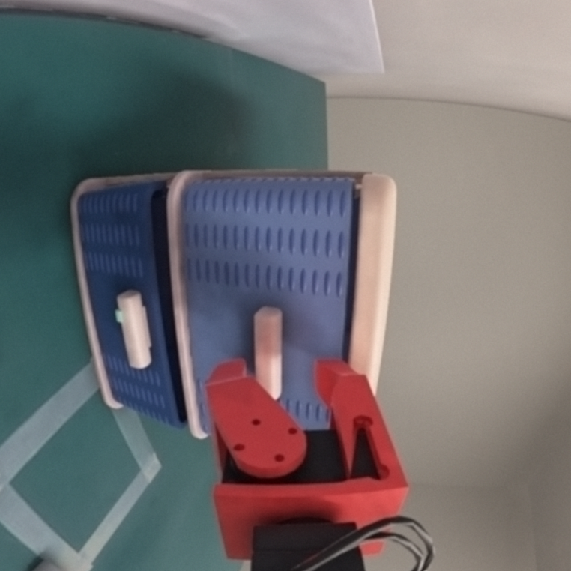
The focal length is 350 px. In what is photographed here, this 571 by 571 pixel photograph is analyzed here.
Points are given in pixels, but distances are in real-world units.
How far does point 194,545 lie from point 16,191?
0.377 meters

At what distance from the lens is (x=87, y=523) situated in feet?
0.528

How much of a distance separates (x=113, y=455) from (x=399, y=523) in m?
0.211

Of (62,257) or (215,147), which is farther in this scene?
(215,147)

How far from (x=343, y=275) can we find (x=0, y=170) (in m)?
0.146

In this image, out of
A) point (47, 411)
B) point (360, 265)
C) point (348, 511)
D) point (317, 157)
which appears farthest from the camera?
point (317, 157)

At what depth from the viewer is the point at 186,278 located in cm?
14.2

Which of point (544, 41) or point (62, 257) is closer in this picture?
point (62, 257)

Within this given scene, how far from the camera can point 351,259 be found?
26.9 centimetres

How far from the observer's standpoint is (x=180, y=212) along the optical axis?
0.444 feet

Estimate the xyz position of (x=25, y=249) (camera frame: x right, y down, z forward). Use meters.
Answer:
(-0.116, -0.015, 0.126)

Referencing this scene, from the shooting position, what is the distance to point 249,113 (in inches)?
13.46

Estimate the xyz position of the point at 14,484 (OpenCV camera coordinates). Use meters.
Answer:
(-0.131, 0.099, 0.115)

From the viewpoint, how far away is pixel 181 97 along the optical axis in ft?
0.735

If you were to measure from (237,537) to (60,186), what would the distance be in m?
0.162

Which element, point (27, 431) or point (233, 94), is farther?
point (233, 94)

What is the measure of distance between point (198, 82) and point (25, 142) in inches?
6.58

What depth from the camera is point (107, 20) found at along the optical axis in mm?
138

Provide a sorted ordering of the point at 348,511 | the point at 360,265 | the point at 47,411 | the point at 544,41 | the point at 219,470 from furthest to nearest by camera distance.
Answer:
the point at 544,41
the point at 47,411
the point at 360,265
the point at 219,470
the point at 348,511

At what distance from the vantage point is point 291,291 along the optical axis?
0.129 m

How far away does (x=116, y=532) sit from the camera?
0.187m

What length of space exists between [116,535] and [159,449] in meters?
0.079

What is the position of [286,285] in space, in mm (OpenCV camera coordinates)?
(0, 0, 129)
